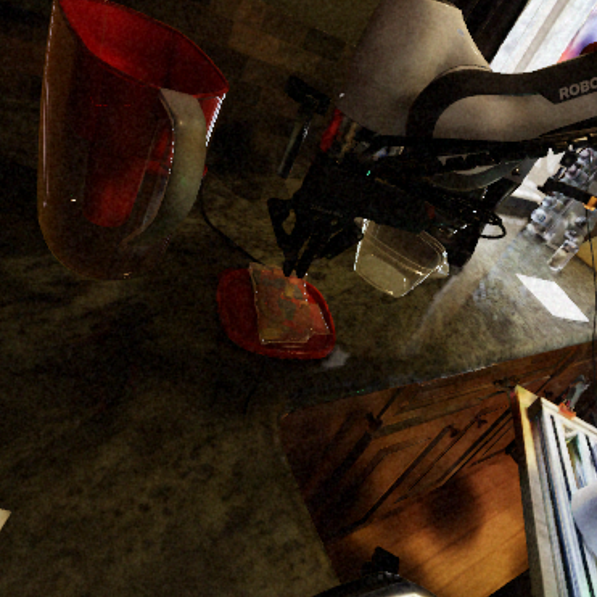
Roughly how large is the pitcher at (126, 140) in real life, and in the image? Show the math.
True size ≈ 30.2 cm
Edges: (107, 279), (144, 14)
Apparent size = √((144 - 107)² + (279 - 14)²) = 268 px
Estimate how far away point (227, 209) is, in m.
0.740
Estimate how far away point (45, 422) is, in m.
0.353
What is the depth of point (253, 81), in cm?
89.9
